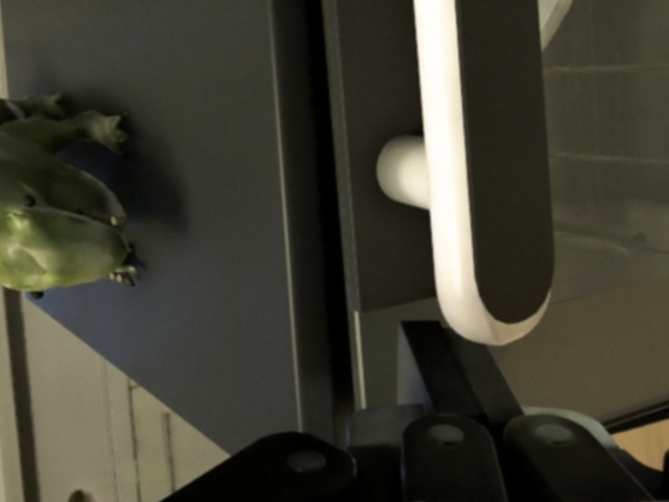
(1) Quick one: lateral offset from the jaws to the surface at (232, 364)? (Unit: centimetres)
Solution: 3.8 centimetres to the left.
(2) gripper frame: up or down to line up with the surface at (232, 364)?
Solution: Down.
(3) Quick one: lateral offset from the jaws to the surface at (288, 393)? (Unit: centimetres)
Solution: 2.6 centimetres to the left.
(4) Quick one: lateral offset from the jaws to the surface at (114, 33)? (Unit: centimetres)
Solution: 7.0 centimetres to the left.
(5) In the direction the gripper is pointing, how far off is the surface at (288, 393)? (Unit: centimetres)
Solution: 1.3 centimetres.
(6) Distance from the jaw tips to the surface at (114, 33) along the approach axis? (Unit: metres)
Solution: 0.089 metres.
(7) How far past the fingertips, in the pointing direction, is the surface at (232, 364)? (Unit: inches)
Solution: 1.3 inches.
